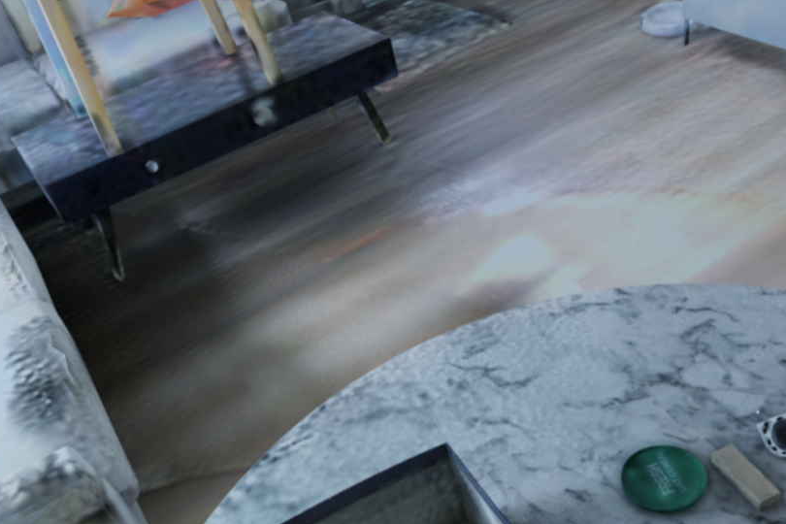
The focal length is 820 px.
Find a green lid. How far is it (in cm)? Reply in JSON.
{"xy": [656, 473], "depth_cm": 83.9}
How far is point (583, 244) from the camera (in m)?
2.439
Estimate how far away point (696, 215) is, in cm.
244.4
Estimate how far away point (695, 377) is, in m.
0.935
